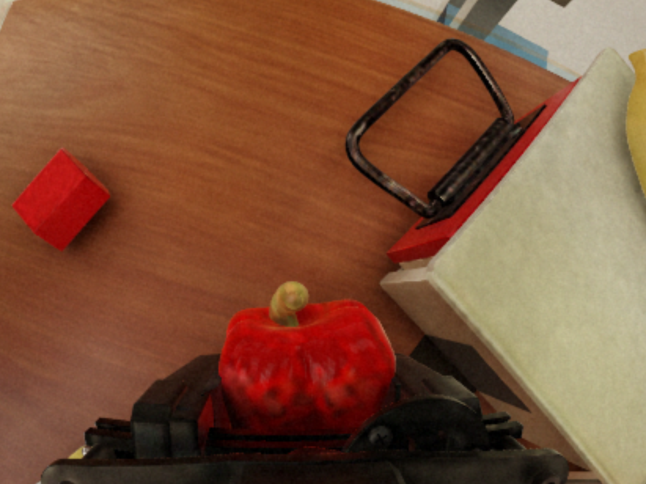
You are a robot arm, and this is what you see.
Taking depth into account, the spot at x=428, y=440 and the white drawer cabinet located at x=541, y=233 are 3.9 inches apart.
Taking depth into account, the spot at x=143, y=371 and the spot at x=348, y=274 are 5.0 inches apart.
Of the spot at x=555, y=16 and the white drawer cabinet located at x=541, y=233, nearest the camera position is the white drawer cabinet located at x=541, y=233.
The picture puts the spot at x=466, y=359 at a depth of 8.4 inches.
